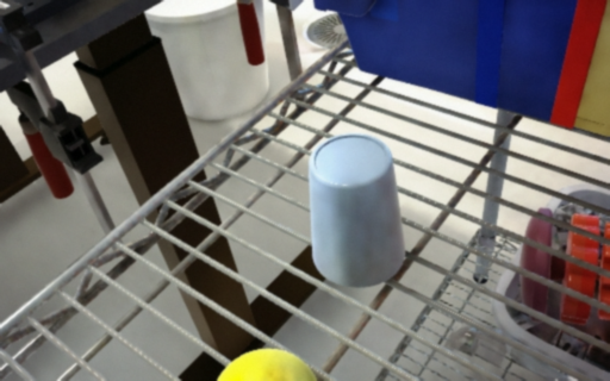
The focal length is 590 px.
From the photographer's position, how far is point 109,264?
1276 mm

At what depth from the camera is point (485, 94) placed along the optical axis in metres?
0.378

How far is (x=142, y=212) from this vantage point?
1.144ft

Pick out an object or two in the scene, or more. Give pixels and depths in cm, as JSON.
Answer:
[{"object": "small cup", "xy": [363, 256], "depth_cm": 28.1}]

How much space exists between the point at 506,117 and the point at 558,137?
638 mm

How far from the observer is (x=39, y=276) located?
127.3cm

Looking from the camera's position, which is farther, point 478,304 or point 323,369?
point 478,304

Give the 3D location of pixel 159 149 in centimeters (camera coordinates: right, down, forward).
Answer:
(-16.9, -4.8, 67.9)

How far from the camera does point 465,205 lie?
1.287 m

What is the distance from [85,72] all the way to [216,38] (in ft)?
2.801

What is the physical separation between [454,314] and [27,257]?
1251mm

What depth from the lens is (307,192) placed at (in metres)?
1.369

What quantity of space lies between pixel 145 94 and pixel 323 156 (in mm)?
415

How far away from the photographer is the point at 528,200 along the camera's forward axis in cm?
127.7

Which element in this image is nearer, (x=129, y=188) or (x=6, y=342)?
(x=6, y=342)

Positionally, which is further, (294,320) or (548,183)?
(548,183)

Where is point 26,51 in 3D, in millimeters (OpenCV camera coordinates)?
(-195, -97, 412)

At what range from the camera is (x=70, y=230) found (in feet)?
4.476
